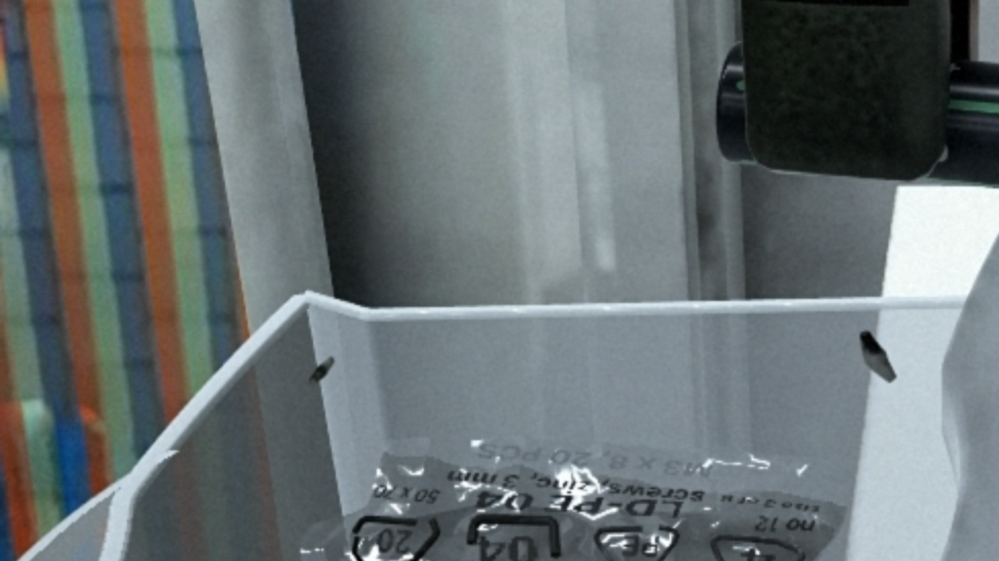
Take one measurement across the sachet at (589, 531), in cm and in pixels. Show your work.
Real size ≈ 7.1 cm
Edges: (304, 524), (833, 538)
Size in pixels = √((833 − 304)² + (538 − 524)²) = 529 px
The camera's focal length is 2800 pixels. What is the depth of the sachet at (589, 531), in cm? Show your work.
Distance from the camera = focal length × real size ÷ size in pixels = 2800 × 7.1 ÷ 529 = 37.6 cm
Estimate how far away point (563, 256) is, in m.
1.39
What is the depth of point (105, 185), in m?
1.31
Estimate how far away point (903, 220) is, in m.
0.75
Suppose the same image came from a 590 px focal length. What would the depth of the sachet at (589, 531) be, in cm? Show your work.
Distance from the camera = focal length × real size ÷ size in pixels = 590 × 7.1 ÷ 529 = 7.9 cm
